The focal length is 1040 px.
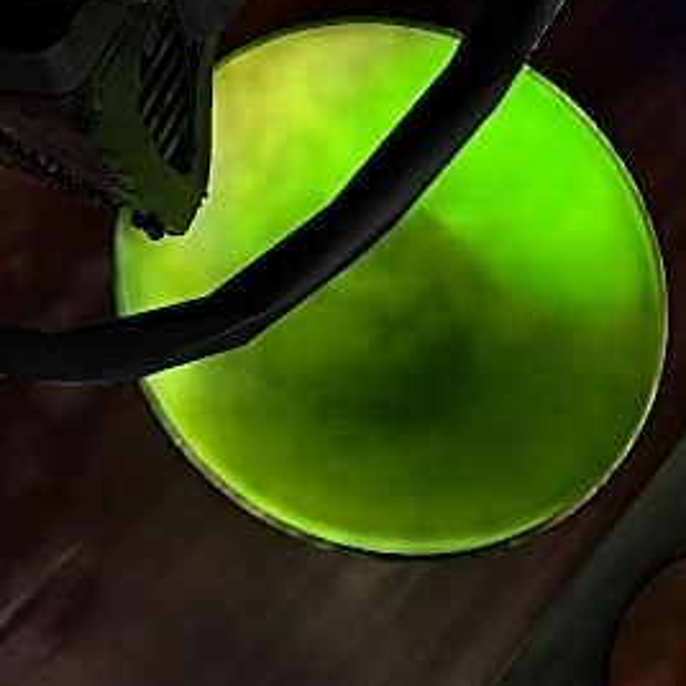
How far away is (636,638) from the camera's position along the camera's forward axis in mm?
267

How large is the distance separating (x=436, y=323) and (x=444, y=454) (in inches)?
1.46

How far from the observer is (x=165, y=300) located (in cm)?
22.3

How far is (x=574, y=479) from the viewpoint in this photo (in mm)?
218

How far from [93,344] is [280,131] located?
0.490 ft

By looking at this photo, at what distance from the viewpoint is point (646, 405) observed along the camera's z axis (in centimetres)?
22.2

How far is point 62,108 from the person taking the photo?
5.67 inches

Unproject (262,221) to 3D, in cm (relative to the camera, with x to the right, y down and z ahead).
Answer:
(-2.0, -3.0, 25.6)

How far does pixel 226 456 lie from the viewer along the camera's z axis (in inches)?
8.17

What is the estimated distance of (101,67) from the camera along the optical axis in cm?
14.5

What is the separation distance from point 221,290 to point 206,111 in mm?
118

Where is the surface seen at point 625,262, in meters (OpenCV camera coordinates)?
(0.065, -0.019, 0.237)

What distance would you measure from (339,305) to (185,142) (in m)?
0.070

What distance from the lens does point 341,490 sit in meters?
0.231

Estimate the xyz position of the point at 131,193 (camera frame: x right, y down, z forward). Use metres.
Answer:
(-0.038, -0.027, 0.187)

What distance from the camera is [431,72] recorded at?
0.242 metres

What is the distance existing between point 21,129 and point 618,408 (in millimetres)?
137
